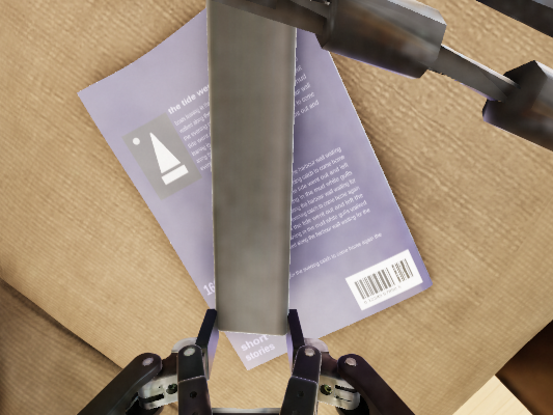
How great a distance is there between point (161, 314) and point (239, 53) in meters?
0.206

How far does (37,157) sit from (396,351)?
32.3cm

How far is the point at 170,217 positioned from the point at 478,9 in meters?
0.245

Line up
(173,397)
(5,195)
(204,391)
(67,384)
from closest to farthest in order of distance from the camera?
(204,391) < (173,397) < (5,195) < (67,384)

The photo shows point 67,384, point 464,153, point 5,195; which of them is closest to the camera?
point 464,153

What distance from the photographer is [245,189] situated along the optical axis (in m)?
0.157

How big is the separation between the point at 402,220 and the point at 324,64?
0.370ft

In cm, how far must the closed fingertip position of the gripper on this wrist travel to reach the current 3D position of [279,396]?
10.2

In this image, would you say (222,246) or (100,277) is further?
(100,277)

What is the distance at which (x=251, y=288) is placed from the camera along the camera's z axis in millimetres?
169

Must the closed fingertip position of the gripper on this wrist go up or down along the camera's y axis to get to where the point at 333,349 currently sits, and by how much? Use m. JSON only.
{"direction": "down", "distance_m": 0.038}

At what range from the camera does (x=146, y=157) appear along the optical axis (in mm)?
186

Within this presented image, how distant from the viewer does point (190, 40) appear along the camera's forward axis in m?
0.172

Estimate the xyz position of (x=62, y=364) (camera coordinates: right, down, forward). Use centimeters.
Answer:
(-20.5, 15.0, 25.2)

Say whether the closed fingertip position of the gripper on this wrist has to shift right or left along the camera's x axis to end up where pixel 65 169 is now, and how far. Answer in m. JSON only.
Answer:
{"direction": "left", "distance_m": 0.149}

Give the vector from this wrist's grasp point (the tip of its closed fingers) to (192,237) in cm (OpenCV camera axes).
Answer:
(-4.5, -5.4, 1.3)

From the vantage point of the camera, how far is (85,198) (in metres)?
0.210

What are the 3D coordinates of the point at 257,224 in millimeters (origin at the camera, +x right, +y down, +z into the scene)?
(-11, 10, 161)

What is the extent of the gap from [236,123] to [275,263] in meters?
0.083

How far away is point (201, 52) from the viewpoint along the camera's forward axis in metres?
0.173

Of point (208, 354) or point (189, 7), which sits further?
point (189, 7)

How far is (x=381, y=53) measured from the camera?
1.63 inches

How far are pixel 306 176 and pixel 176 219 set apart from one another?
3.79 inches

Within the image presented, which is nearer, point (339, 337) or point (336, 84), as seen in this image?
point (336, 84)

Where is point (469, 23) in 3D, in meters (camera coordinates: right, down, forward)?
(0.124, -0.119, 0.186)

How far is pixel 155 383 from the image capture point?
0.124 metres

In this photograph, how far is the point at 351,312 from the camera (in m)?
0.207
